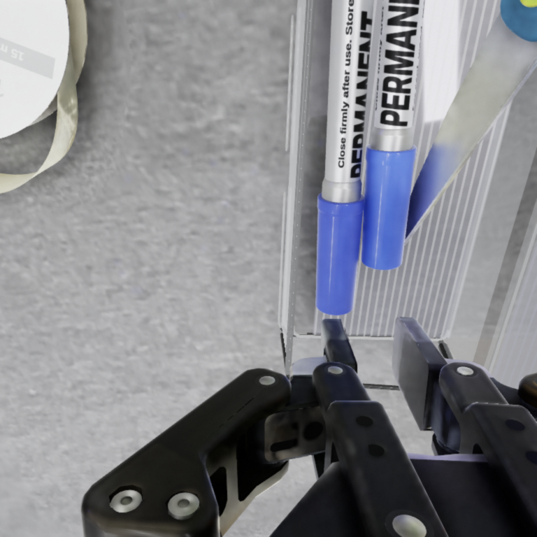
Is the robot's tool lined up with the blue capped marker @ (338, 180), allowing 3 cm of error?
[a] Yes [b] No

[b] No

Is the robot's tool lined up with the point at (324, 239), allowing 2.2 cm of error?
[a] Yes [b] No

[b] No

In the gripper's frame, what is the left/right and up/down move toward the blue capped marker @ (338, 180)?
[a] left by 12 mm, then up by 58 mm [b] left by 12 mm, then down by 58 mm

[a] left by 12 mm, then up by 58 mm

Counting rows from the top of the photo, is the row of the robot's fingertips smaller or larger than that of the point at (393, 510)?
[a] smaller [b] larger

[a] smaller

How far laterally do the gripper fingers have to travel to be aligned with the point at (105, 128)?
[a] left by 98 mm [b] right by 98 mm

[a] left by 98 mm

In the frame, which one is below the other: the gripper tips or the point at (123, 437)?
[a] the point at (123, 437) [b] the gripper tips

[a] the point at (123, 437)

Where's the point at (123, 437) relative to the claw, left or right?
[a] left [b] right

[a] left

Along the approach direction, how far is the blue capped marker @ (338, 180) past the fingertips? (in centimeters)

0.8 cm

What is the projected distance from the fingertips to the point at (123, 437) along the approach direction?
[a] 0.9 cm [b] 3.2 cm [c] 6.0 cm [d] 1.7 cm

[c] 6.0 cm

